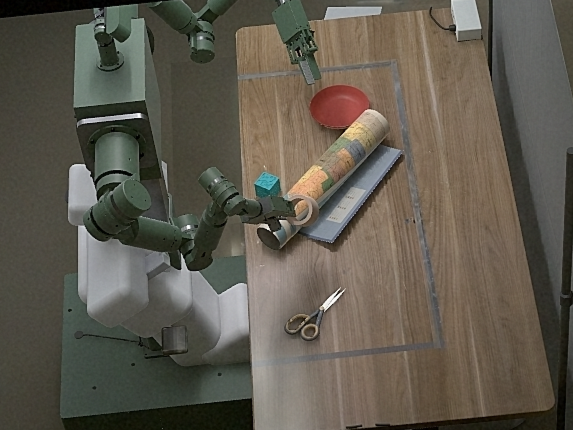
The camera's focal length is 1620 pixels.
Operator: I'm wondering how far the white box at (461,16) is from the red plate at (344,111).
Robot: That's roughly 0.48m.
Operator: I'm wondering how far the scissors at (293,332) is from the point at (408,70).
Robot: That's roughly 1.00m.
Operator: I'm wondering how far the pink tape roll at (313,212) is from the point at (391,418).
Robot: That's roughly 0.57m.
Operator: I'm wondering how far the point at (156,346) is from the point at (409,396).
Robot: That's roughly 1.07m.
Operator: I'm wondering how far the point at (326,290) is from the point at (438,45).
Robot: That's roughly 0.97m.
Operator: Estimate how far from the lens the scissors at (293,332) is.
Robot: That's 4.14m.
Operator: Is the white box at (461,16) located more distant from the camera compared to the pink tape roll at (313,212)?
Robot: Yes
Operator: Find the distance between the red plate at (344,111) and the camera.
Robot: It's about 4.66m away.
